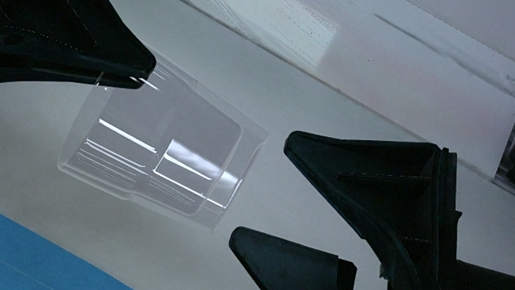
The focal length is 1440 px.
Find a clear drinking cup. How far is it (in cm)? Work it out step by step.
Location: (198, 142)
Edges: (86, 96), (241, 185)
Apparent size = √((241 - 86)² + (185 - 96)²) = 179 px
True size ≈ 9.3 cm
Distance from the camera = focal length · true size / apparent size = 1440 · 9.3 / 179 = 74.8 cm
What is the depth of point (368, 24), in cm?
112.7
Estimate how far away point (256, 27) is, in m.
1.087
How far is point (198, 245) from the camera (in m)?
0.956
